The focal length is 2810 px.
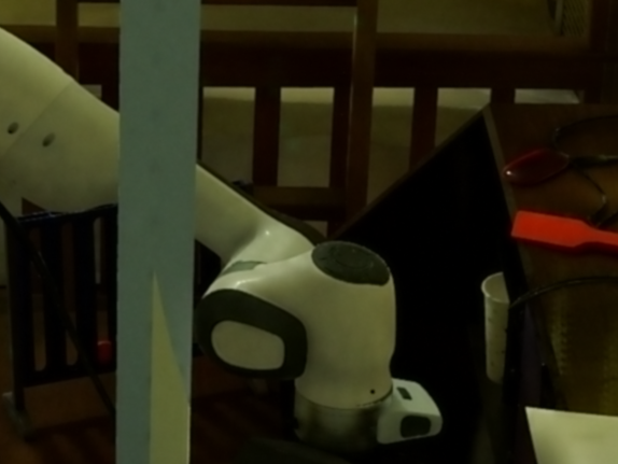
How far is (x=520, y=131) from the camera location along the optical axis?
3117 mm

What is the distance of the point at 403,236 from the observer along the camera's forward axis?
3.239m

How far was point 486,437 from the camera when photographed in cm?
301.0

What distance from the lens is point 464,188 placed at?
10.548ft

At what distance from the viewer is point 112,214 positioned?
2946mm

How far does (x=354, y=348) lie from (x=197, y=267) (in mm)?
1381

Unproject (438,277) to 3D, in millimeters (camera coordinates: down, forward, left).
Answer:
(53, 3265, -151)

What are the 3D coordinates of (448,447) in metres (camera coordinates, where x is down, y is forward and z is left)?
(0.230, 2.989, -0.149)

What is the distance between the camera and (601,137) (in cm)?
311.1

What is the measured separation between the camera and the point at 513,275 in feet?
10.014

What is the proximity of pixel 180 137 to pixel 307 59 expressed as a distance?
2.096 m

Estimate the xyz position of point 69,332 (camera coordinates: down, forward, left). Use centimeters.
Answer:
(9.2, 257.2, 21.9)

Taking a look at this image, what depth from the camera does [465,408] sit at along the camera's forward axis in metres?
3.064

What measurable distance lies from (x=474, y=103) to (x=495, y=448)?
916mm

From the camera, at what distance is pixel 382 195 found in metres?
3.224
